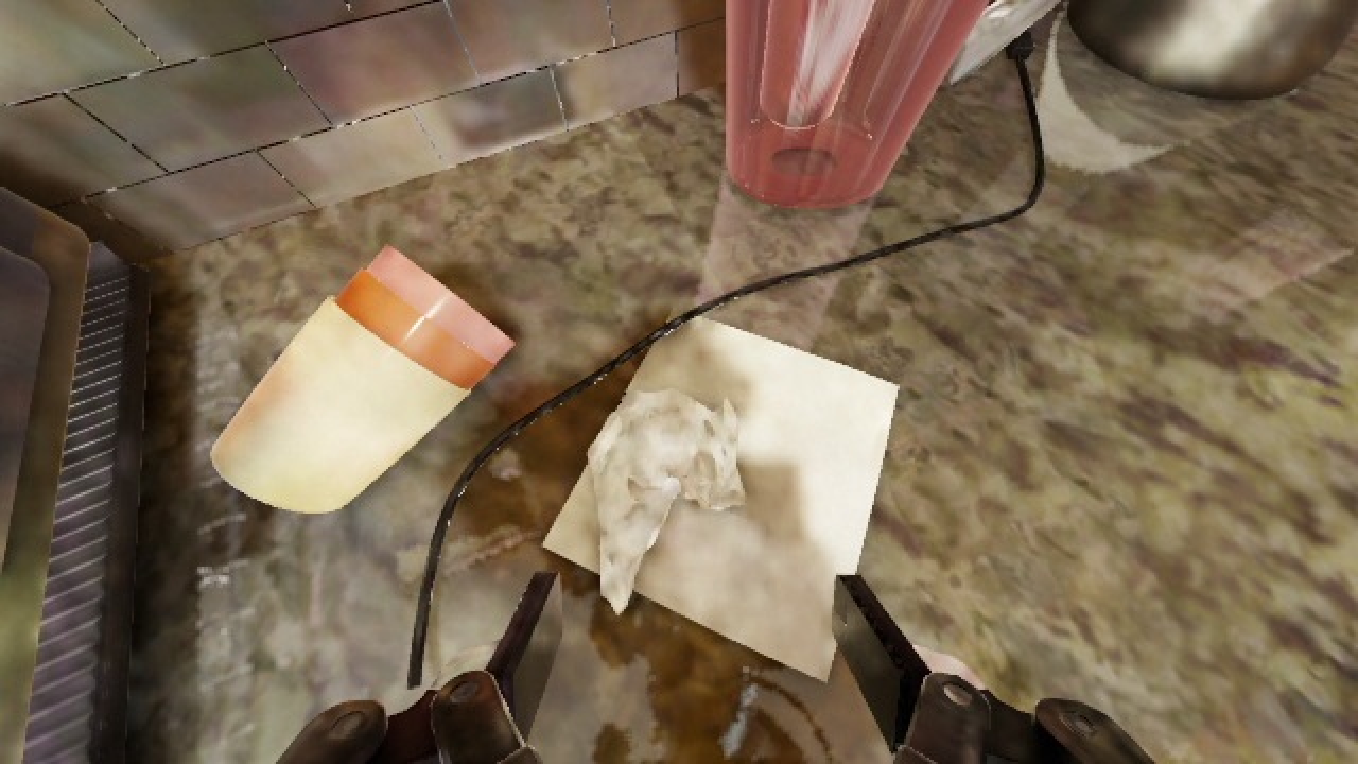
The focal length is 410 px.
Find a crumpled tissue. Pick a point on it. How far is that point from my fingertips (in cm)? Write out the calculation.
Where the fingertips would meet: at (696, 576), depth ≈ 14.1 cm
Crumpled tissue: at (648, 444), depth ≈ 19.3 cm
Forward = object depth - fingertip depth = 19.3 - 14.1 = 5.2 cm
Right of the fingertips ≈ -2.1 cm
Down from the fingertips ≈ -3.7 cm
Total distance = √(forward² + right² + down²) = √(5.2² + (-2.1)² + (-3.7)²) = 6.7 cm
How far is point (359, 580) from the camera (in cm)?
20.5
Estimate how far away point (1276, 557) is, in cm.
20.2
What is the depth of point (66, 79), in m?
0.208
